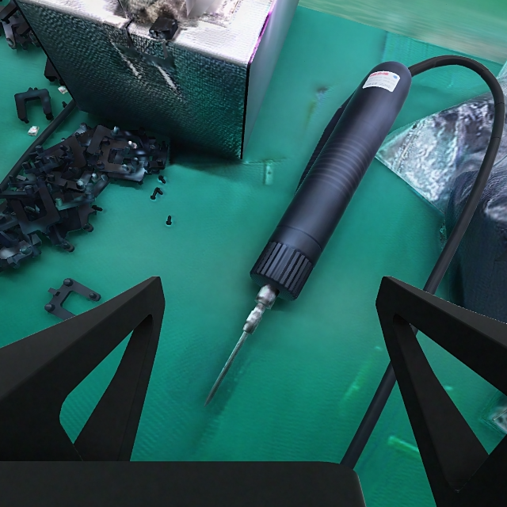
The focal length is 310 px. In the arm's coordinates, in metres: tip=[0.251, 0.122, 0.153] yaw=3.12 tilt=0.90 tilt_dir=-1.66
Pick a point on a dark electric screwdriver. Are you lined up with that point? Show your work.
Dark electric screwdriver: at (339, 150)
Going straight down, the gripper lands at: (256, 312)
Offset right in the picture ≈ 0.053 m
Offset up in the picture ≈ 0.102 m
Picture right, in the arm's axes = (cos(yaw), sin(yaw)) = (cos(3.12), sin(3.12)) = (-1.000, 0.022)
Picture up, in the arm's axes = (-sin(yaw), cos(yaw)) = (-0.022, -1.000)
Move = offset right × picture right + offset up × picture up = 0.053 × (-1.000, 0.022) + 0.102 × (-0.022, -1.000) = (-0.055, -0.101) m
Goal = tip + move = (0.251, 0.122) + (-0.055, -0.101) = (0.196, 0.021) m
Length of the move = √((-0.055)² + (-0.101)²) = 0.115 m
Lined up (within 0.02 m)? 0.115 ≥ 0.02, so no
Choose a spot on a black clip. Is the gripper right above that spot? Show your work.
Black clip: at (16, 203)
Going straight down, the gripper lands at: (256, 312)
Offset right in the picture ≈ -0.142 m
Offset up in the picture ≈ 0.063 m
Picture right, in the arm's axes = (cos(yaw), sin(yaw)) = (cos(3.12), sin(3.12)) = (-1.000, 0.022)
Picture up, in the arm's axes = (-sin(yaw), cos(yaw)) = (-0.022, -1.000)
Move = offset right × picture right + offset up × picture up = -0.142 × (-1.000, 0.022) + 0.063 × (-0.022, -1.000) = (0.141, -0.066) m
Goal = tip + move = (0.251, 0.122) + (0.141, -0.066) = (0.392, 0.056) m
Length of the move = √(0.141² + (-0.066)²) = 0.156 m
Lined up (within 0.02 m)? 0.156 ≥ 0.02, so no
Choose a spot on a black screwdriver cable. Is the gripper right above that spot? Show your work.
Black screwdriver cable: at (468, 62)
Going straight down, the gripper lands at: (256, 312)
Offset right in the picture ≈ 0.165 m
Offset up in the picture ≈ 0.191 m
Picture right, in the arm's axes = (cos(yaw), sin(yaw)) = (cos(3.12), sin(3.12)) = (-1.000, 0.022)
Picture up, in the arm's axes = (-sin(yaw), cos(yaw)) = (-0.022, -1.000)
Move = offset right × picture right + offset up × picture up = 0.165 × (-1.000, 0.022) + 0.191 × (-0.022, -1.000) = (-0.169, -0.187) m
Goal = tip + move = (0.251, 0.122) + (-0.169, -0.187) = (0.082, -0.065) m
Length of the move = √((-0.169)² + (-0.187)²) = 0.252 m
Lined up (within 0.02 m)? 0.252 ≥ 0.02, so no
